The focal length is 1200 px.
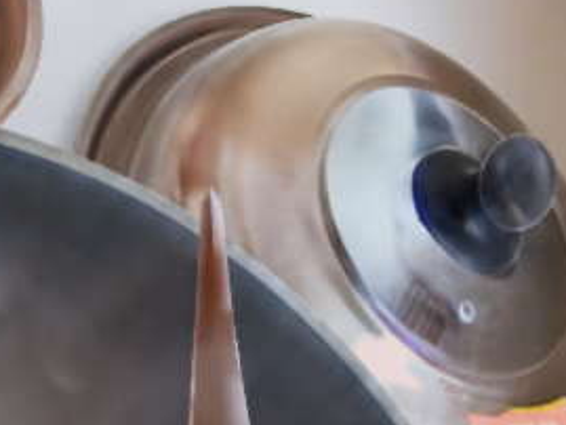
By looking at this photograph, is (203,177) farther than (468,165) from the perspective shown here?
No

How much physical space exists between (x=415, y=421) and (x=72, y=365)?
21.1cm

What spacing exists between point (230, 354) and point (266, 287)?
0.18m

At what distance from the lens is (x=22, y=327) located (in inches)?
14.03

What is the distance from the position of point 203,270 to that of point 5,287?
6.43 inches

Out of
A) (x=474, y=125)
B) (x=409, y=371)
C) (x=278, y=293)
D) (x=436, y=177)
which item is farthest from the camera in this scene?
(x=474, y=125)

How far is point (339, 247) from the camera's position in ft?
1.79

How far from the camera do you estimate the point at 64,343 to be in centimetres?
36.1

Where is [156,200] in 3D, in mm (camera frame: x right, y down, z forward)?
(-35, -3, 336)

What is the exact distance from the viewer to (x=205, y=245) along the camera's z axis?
208 mm

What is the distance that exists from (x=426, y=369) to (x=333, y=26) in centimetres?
19.8

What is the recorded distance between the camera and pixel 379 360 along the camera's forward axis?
53.0 centimetres

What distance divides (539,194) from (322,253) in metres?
0.10

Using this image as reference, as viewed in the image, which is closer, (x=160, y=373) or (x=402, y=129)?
(x=160, y=373)

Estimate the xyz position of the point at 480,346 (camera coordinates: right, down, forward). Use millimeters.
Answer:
(92, 62, 562)

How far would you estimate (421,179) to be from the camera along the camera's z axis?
0.57m

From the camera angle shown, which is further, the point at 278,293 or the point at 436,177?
the point at 436,177

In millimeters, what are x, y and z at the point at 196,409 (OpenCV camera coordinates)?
(-9, 21, 126)

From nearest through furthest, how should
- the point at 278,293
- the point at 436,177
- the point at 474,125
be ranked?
the point at 278,293 < the point at 436,177 < the point at 474,125

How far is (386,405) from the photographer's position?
34.9 cm

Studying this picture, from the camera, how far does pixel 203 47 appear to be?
2.147ft

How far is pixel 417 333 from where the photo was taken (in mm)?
544

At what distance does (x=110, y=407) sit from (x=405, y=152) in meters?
0.27
